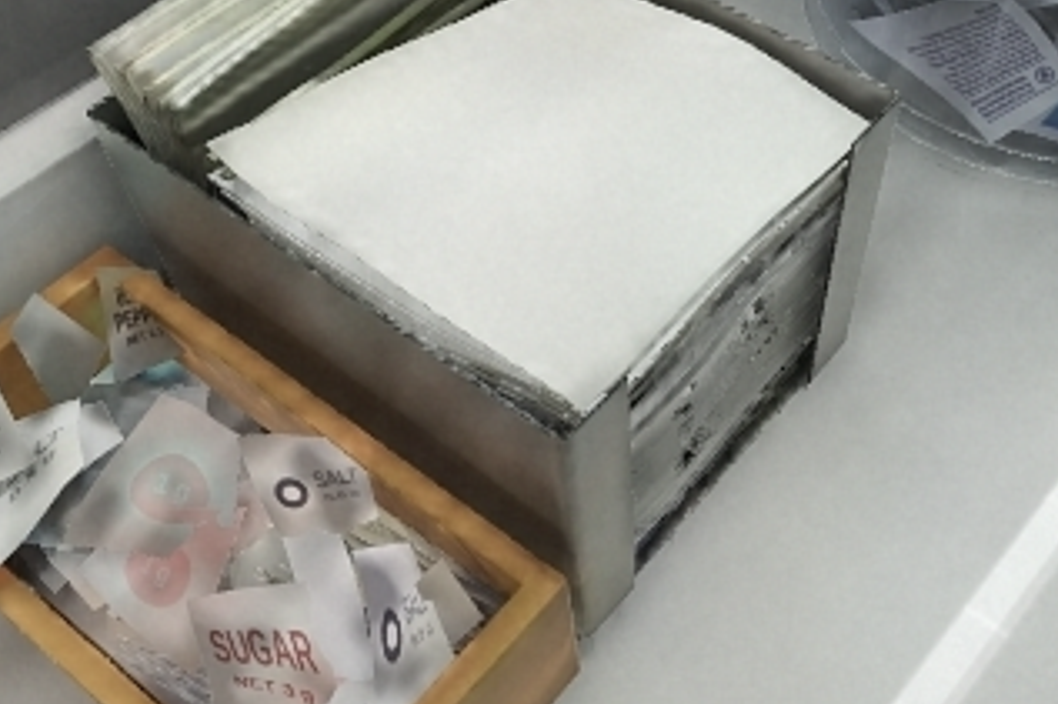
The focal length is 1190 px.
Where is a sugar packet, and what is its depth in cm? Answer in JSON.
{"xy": [292, 685], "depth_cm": 28.2}
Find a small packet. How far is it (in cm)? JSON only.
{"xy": [138, 582], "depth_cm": 29.7}
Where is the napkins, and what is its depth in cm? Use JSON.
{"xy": [275, 41], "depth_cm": 31.6}
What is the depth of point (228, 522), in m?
0.304
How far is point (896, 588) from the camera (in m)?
0.358
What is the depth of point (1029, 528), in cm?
36.9
